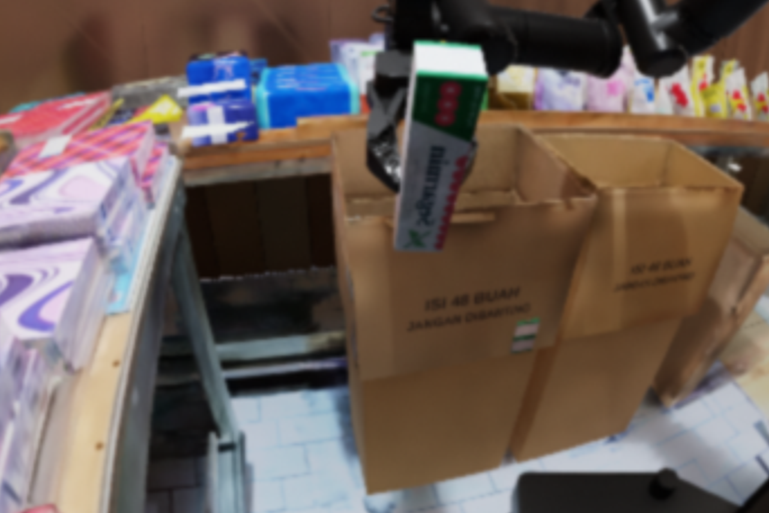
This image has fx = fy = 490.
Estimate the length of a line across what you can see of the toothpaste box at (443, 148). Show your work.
Actual span ≈ 4.6 cm
Edges: (402, 144), (469, 151)
Span in pixels = sqrt((469 - 402)^2 + (151 - 144)^2) = 67 px
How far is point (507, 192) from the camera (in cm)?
102.1
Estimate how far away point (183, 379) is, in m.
1.425
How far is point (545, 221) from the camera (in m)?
0.709
